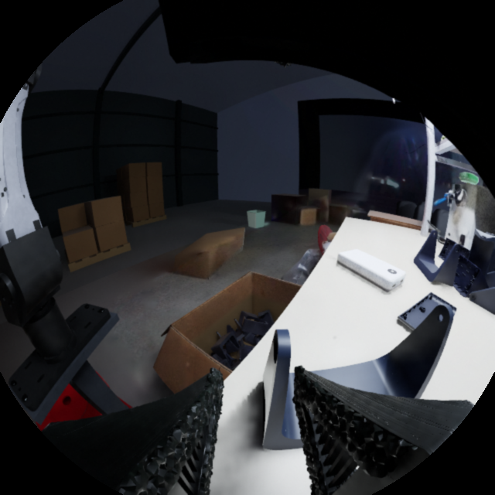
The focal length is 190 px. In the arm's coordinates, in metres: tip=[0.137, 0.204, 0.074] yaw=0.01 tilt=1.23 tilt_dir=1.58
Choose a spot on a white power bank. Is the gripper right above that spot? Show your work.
White power bank: pixel (370, 269)
Spot straight below the gripper: (254, 428)
Error right in the picture ≈ 0.228 m
Error up in the picture ≈ 0.229 m
Picture right, in the arm's axes = (cos(yaw), sin(yaw)) = (cos(0.01), sin(0.01)) = (1.000, 0.010)
Picture up, in the arm's axes = (-sin(yaw), cos(yaw)) = (-0.010, 1.000)
Move = error right × picture right + error up × picture up = 0.228 × (1.000, 0.010) + 0.229 × (-0.010, 1.000) = (0.226, 0.231) m
Target = tip + move = (0.137, 0.204) + (0.226, 0.231) = (0.363, 0.435) m
Distance to move = √(0.226² + 0.231²) = 0.323 m
Lined up (within 0.02 m)? 0.323 ≥ 0.02, so no
